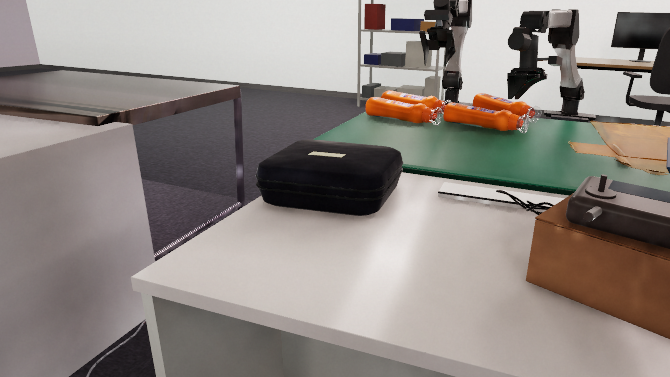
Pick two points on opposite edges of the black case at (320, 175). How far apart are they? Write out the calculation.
Real size ≈ 29.5 cm
Endpoints: (257, 170), (397, 183)
Size in the image = √((397 - 257)² + (183 - 170)²) = 141 px
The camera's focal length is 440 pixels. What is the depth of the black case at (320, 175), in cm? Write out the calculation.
Depth = focal length × real size / size in the image = 440 × 29.5 / 141 = 92.1 cm
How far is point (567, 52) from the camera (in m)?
1.62
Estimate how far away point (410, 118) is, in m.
1.59
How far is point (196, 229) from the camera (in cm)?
203.0
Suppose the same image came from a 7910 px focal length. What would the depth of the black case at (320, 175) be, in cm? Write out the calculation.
Depth = focal length × real size / size in the image = 7910 × 29.5 / 141 = 1654.9 cm
